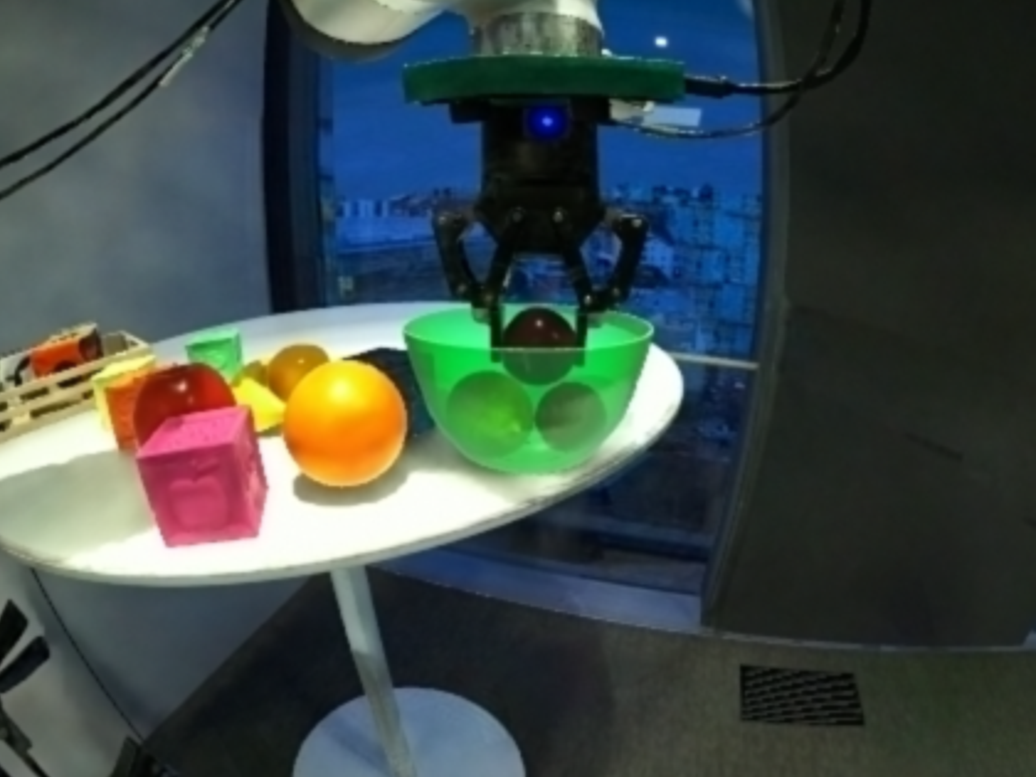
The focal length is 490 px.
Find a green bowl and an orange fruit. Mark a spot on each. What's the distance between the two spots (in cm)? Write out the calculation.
Green bowl: at (556, 393), depth ≈ 23.0 cm
Orange fruit: at (329, 425), depth ≈ 23.1 cm
Difference across the image ≈ 11.1 cm
Depth difference = 23.1 - 23.0 = 0.1 cm
Straight-line distance = sqrt(difference across the image^2 + depth difference^2) = sqrt(11.1^2 + 0.1^2) = 11.1 cm
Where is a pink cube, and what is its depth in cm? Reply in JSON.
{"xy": [210, 492], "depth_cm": 20.7}
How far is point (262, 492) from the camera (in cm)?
25.6
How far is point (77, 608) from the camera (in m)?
0.844
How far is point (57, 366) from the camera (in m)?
0.407
